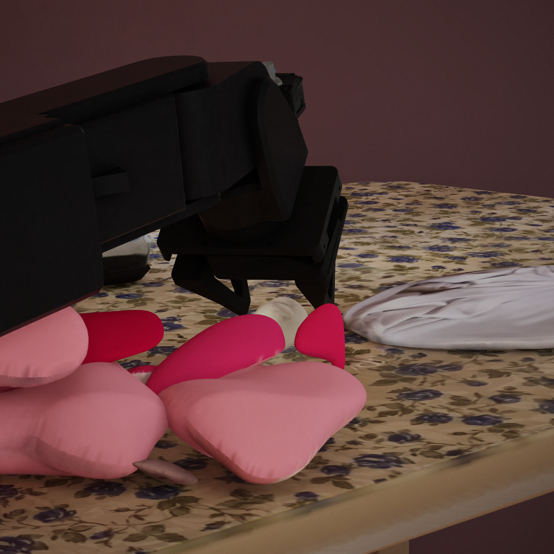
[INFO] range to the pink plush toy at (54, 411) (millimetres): 848
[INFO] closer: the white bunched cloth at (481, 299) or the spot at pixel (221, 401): spot at pixel (221, 401)
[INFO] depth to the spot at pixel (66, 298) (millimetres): 806
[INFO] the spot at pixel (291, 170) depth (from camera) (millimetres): 1027
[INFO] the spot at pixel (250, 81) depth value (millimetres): 985
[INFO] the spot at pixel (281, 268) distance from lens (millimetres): 1056
